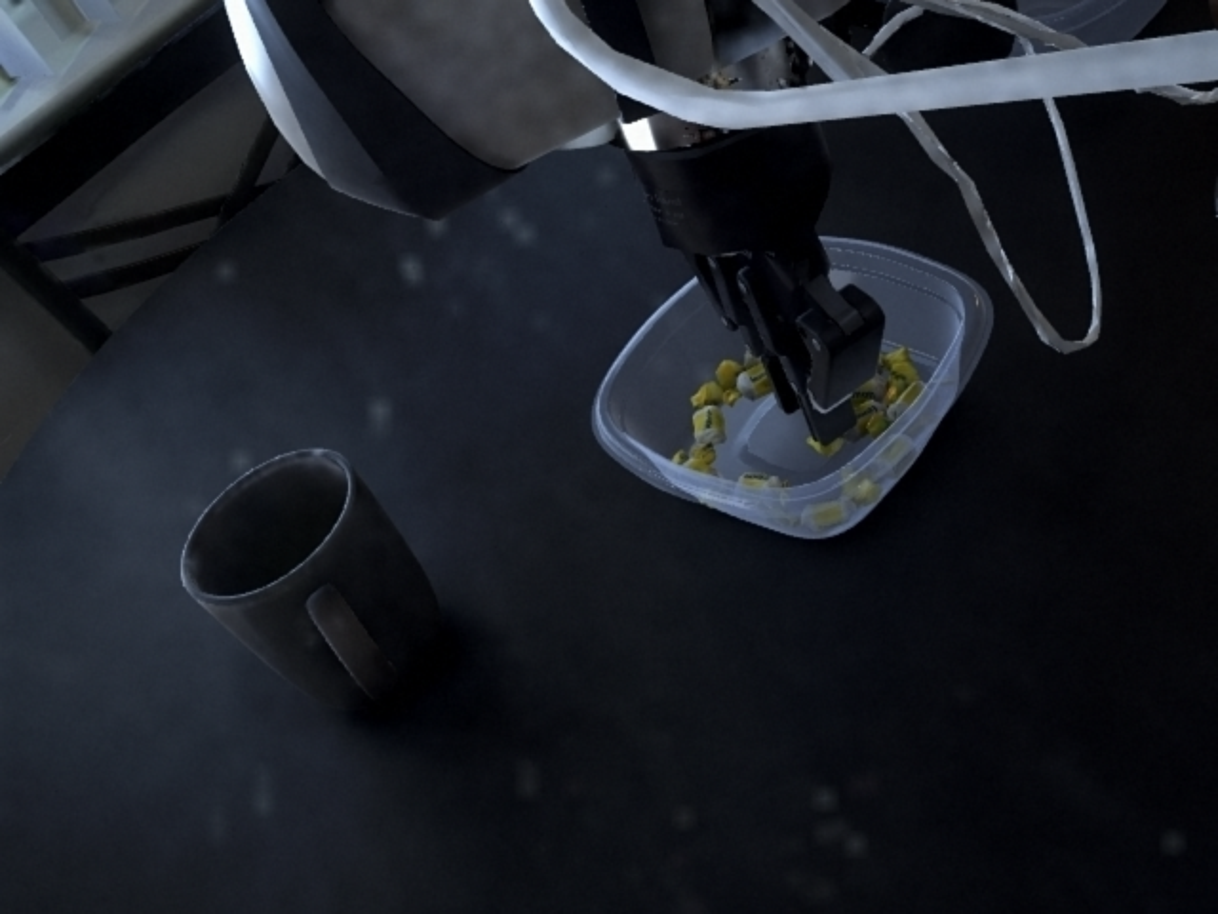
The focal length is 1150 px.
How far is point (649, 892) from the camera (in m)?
0.448
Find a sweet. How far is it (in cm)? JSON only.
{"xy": [705, 398], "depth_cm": 61.4}
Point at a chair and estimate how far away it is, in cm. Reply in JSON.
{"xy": [88, 155], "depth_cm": 104.7}
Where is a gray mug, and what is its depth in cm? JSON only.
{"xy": [322, 555], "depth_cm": 49.3}
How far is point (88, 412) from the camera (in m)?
0.889
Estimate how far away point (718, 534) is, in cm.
56.4
